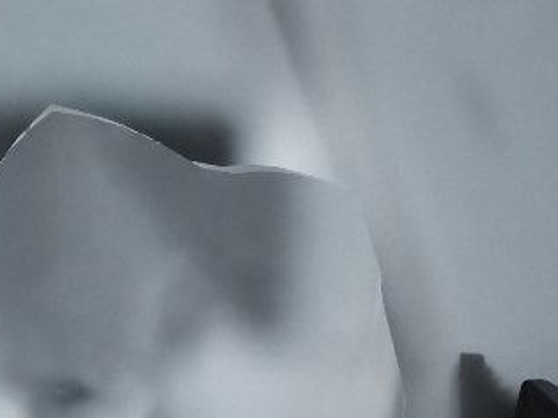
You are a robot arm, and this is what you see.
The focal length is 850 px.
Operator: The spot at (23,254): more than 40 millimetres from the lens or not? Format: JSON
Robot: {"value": true}
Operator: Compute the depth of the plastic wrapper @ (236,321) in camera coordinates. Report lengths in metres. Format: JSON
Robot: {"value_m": 0.097}
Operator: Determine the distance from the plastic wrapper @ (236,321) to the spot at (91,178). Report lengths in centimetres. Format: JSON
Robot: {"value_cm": 2.4}
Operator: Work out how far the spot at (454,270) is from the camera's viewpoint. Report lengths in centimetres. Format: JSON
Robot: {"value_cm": 13.4}
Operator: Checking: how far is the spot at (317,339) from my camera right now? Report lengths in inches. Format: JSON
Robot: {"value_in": 3.9}
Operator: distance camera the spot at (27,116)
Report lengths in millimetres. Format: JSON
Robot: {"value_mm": 128}
